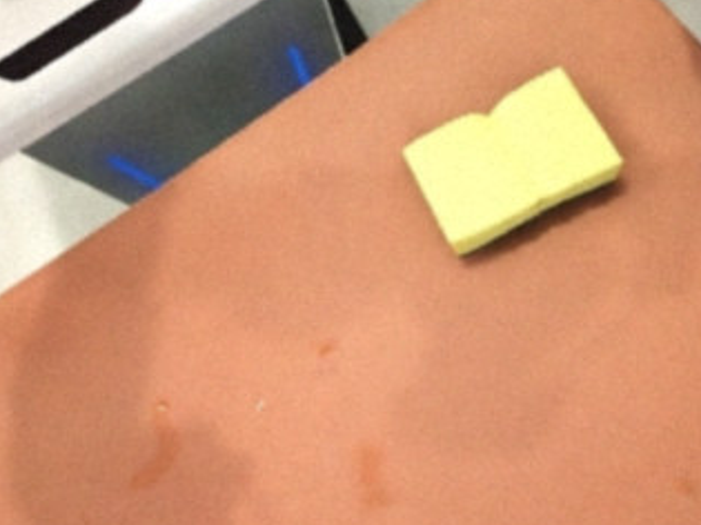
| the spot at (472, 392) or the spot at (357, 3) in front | the spot at (472, 392) |
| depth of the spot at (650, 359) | 318 mm |
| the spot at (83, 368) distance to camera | 423 mm |
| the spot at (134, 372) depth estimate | 410 mm |
